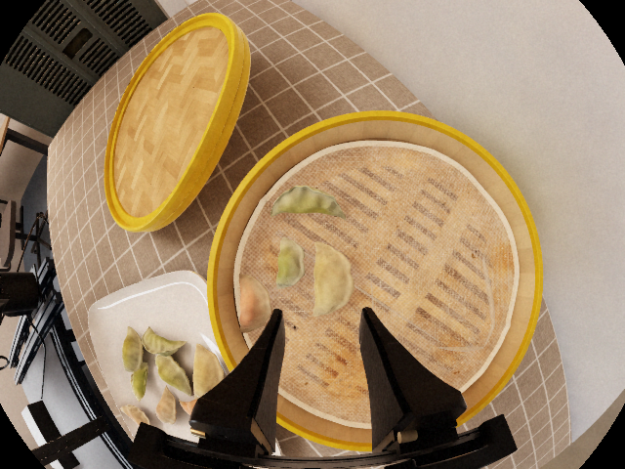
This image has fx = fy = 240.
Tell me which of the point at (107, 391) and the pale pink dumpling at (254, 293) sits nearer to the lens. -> It's the pale pink dumpling at (254, 293).
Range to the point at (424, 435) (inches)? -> I'd say 2.4 inches.
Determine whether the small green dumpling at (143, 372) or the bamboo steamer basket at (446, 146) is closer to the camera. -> the bamboo steamer basket
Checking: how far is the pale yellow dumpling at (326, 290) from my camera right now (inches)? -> About 6.5 inches from the camera.
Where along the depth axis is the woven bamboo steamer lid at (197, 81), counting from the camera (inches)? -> Roughly 7.4 inches.
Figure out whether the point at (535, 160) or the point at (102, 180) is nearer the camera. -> Going with the point at (535, 160).
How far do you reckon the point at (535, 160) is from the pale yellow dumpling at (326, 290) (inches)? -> Approximately 7.9 inches.
